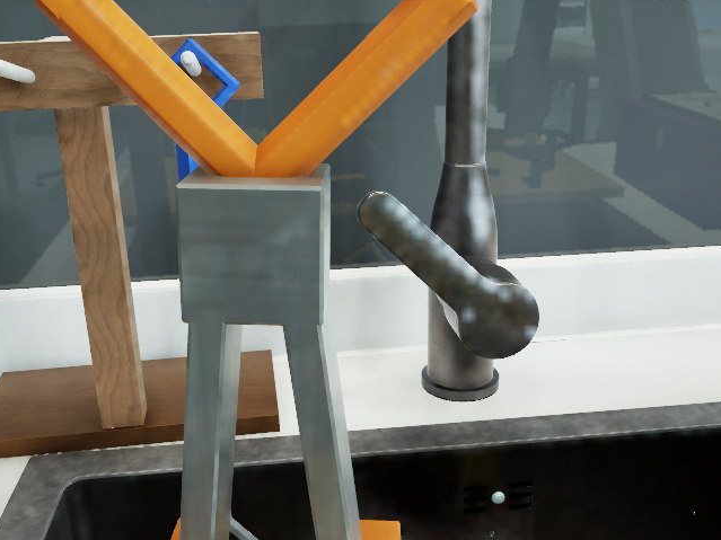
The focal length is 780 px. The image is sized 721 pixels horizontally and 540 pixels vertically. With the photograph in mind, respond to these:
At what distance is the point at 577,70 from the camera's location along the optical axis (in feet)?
1.638

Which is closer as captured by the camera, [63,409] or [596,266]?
[63,409]

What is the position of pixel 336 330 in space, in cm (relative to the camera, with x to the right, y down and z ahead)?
(-1.6, 4.1, 52.4)

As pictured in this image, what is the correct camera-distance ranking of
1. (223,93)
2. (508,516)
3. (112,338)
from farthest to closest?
(508,516), (112,338), (223,93)

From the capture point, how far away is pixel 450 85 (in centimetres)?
42.3

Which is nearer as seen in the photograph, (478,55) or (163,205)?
(478,55)

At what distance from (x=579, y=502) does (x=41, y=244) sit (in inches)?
14.15

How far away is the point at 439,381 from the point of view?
0.472m

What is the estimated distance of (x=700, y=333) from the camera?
1.808 ft

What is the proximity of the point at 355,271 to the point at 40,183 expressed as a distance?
0.680 feet

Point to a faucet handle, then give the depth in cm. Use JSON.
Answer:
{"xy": [484, 318], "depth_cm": 39.4}

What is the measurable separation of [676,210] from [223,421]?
53.0cm

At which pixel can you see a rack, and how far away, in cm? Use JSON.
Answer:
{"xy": [141, 403], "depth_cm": 42.4}

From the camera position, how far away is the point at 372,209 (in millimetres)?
368

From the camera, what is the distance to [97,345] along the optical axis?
0.406 metres

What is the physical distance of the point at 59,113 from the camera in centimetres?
36.6

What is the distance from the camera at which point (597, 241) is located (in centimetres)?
54.2

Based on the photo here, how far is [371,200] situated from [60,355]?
10.16 inches

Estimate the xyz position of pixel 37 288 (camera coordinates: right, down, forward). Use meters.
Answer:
(-0.209, 0.012, 0.502)
